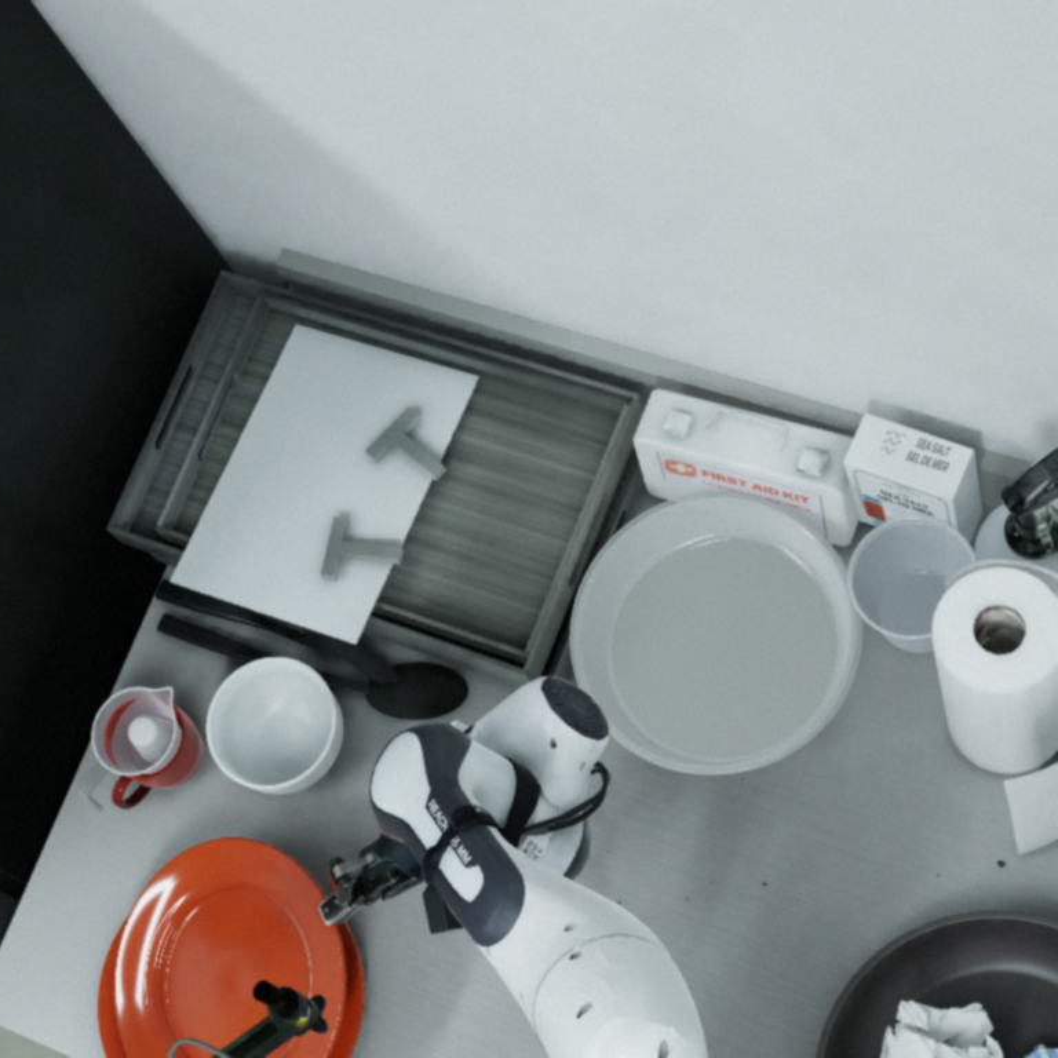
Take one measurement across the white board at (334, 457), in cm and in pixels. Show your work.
True span ≈ 29.6 cm
Edge pixels: (263, 613), (384, 349)
Apparent span = √((384 − 263)² + (613 − 349)²) = 290 px
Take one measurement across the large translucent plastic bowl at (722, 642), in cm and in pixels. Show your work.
True span ≈ 26.6 cm
Edge pixels: (640, 515), (793, 752)
Apparent span = √((793 − 640)² + (752 − 515)²) = 282 px
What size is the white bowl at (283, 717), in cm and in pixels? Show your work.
True span ≈ 13.1 cm
Edge pixels: (206, 725), (343, 725)
Apparent span = 343 − 206 = 137 px
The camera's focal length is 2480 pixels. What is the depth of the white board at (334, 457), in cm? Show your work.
Depth = focal length × true span ÷ apparent span = 2480 × 29.6 ÷ 290 = 253.1 cm
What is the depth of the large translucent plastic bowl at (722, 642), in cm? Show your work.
Depth = focal length × true span ÷ apparent span = 2480 × 26.6 ÷ 282 = 233.9 cm
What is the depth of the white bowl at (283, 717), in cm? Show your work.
Depth = focal length × true span ÷ apparent span = 2480 × 13.1 ÷ 137 = 237.1 cm
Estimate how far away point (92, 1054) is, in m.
2.361
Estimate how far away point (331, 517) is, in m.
2.385
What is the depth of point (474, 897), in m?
1.799
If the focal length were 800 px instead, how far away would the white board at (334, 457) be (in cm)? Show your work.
Depth = focal length × true span ÷ apparent span = 800 × 29.6 ÷ 290 = 81.7 cm
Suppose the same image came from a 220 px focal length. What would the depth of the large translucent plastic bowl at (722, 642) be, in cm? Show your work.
Depth = focal length × true span ÷ apparent span = 220 × 26.6 ÷ 282 = 20.8 cm
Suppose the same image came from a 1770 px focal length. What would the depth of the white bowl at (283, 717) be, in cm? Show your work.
Depth = focal length × true span ÷ apparent span = 1770 × 13.1 ÷ 137 = 169.2 cm
